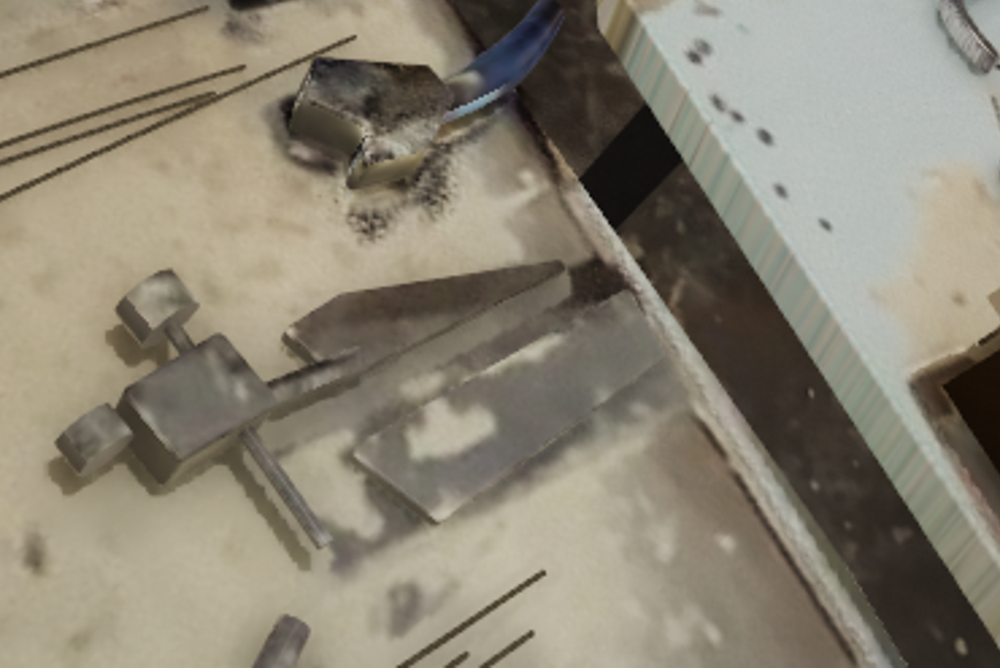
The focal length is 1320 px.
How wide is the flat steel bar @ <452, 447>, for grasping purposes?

Approximately 24 millimeters

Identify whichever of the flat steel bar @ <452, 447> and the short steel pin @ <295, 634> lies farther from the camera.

The flat steel bar

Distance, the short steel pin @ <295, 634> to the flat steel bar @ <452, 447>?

Approximately 62 millimeters

